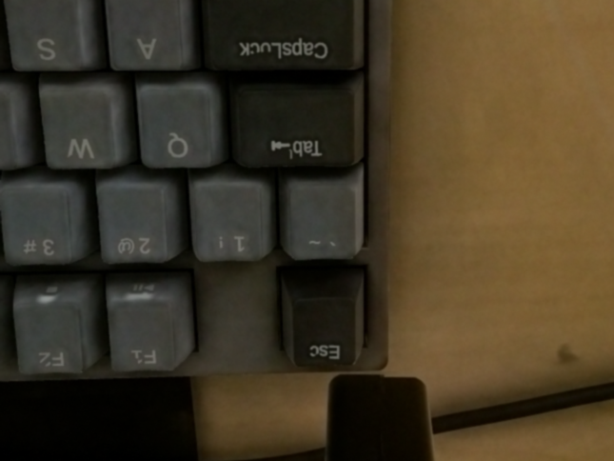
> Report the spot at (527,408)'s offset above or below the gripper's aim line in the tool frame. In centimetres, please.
6.1 centimeters down
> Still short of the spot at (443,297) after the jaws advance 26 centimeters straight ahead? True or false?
false
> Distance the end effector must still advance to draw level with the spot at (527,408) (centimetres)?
10.2 centimeters
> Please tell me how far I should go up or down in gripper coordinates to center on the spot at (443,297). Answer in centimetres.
3.2 centimeters down
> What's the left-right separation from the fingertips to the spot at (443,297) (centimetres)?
1.9 centimeters right
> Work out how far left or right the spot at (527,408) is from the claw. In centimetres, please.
4.2 centimeters right
